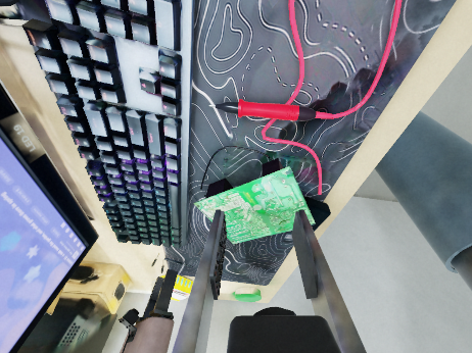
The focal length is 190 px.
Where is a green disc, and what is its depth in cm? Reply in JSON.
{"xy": [245, 297], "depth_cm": 64.1}
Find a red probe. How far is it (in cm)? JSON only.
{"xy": [286, 114], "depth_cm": 21.4}
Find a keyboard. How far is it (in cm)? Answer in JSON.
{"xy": [125, 22], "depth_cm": 15.4}
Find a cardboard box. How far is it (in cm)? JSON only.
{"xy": [94, 274], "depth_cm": 51.9}
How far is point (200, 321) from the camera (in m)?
0.08
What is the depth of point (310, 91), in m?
0.21
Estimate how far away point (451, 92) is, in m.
0.90
